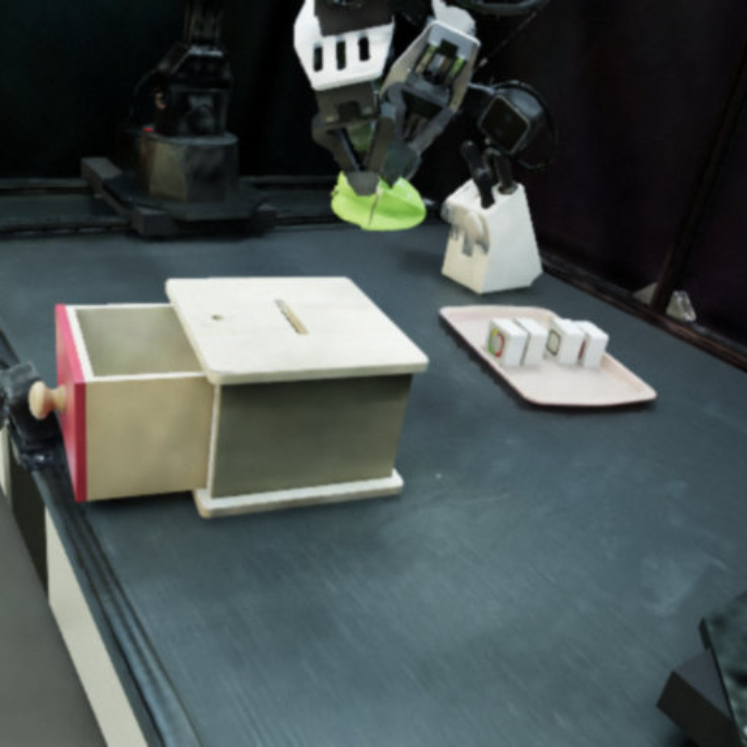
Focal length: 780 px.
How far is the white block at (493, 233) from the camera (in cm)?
95.6
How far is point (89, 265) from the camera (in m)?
0.877
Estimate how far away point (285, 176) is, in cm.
128.6
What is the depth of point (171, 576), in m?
0.464
